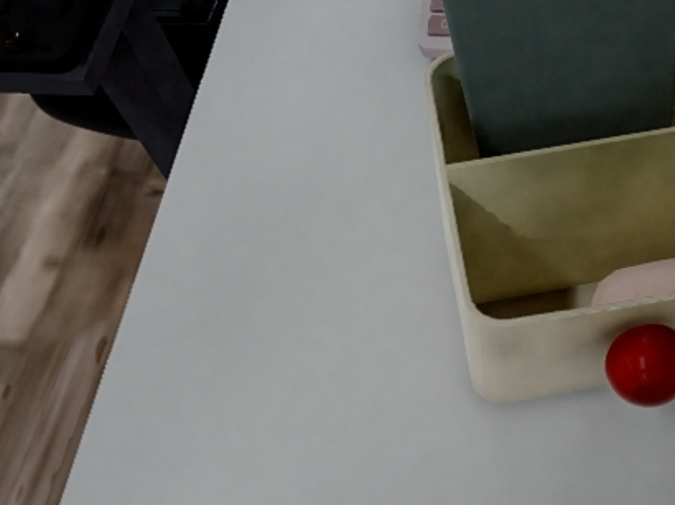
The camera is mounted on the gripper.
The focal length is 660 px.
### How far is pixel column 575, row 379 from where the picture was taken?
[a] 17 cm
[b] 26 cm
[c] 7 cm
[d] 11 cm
[b]

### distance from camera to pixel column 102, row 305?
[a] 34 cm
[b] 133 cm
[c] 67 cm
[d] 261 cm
[b]

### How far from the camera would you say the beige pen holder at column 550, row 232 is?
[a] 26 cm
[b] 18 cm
[a]

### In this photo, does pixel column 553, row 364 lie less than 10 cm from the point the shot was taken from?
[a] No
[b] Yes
[a]

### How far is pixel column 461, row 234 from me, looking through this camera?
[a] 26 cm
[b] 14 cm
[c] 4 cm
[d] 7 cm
[a]

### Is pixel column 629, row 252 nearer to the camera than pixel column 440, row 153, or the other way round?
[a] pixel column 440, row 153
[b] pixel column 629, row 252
[a]

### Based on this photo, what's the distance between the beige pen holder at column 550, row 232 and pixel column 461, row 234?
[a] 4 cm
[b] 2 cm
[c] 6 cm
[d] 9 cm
[a]

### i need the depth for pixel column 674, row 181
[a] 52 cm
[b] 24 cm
[b]

